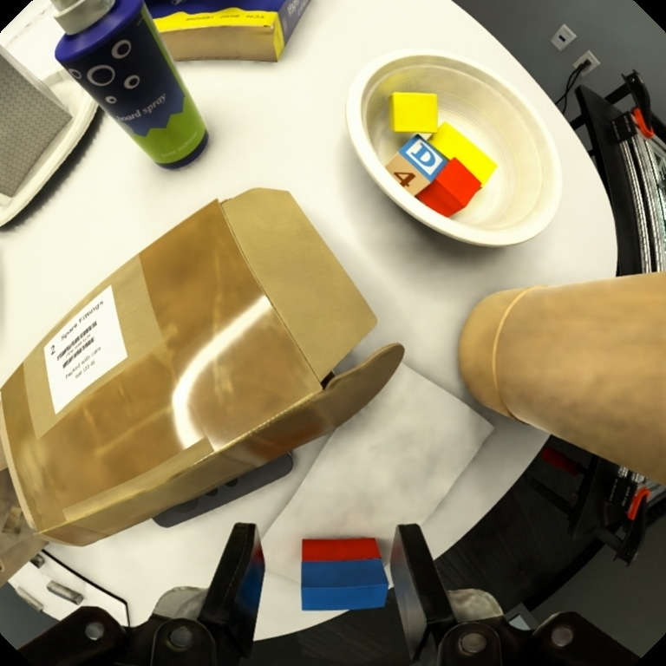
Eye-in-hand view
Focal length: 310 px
Query: I want to know how far the spot at pixel (305, 318) is from the camera.
Result: 5.2 in
Query: What's the difference between how far the long yellow block at pixel (447, 140) is and how far the whiteboard spray bottle at pixel (116, 68) is from the camera?
Result: 3.7 in
Query: What's the distance to the yellow cube block at pixel (403, 107) from the camera position?
Result: 6.1 in
